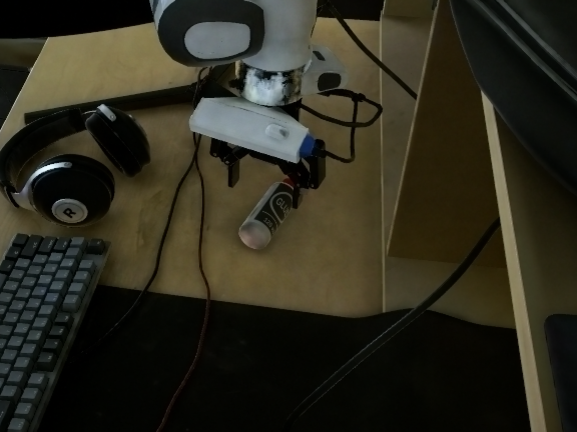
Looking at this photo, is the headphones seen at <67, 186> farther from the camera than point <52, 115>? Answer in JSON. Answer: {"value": false}
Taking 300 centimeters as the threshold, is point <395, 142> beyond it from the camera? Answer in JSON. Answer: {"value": false}
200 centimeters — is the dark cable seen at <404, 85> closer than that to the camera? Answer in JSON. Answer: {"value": true}
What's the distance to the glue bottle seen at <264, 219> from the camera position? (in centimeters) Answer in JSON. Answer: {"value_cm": 108.1}
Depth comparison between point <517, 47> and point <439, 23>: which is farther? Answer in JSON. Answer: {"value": "point <439, 23>"}
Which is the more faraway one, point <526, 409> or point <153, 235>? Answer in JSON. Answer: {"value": "point <153, 235>"}
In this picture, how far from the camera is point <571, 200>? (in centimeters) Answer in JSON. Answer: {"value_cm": 45.7}
